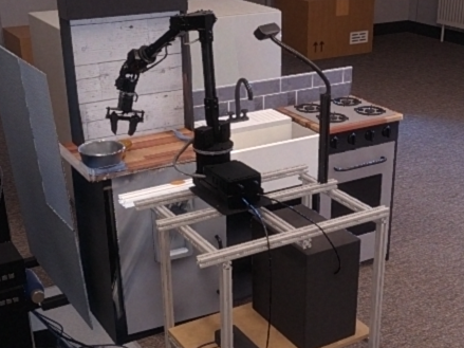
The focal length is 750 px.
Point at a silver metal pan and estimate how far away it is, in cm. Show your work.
Location: (111, 149)
Edge pixels: (81, 157), (123, 148)
Size in pixels = sqrt((123 - 81)^2 + (157 - 148)^2) = 43 px
True size: about 11.5 cm
Distance = focal length * true size / size in pixels = 750 * 11.5 / 43 = 200.6 cm
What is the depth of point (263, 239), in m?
1.56
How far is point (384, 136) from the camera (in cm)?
237.0
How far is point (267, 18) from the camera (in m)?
3.00
